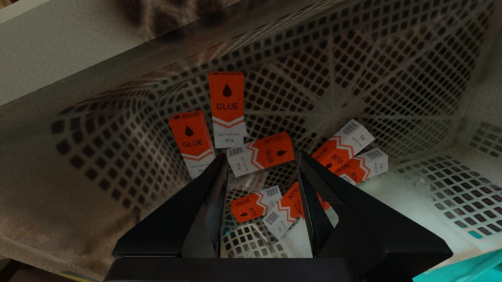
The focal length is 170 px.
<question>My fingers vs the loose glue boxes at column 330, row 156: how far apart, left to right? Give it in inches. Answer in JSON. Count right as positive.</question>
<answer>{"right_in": 4.4}</answer>
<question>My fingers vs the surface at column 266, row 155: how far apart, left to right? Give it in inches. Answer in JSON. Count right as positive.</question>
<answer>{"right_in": 0.5}</answer>
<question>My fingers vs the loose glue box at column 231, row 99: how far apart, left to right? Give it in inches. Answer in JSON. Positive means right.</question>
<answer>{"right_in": -1.2}</answer>
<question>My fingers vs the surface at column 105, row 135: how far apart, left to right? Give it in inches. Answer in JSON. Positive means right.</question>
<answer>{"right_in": -5.0}</answer>
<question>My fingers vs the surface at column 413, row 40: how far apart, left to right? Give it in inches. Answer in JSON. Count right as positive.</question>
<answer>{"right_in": 7.4}</answer>
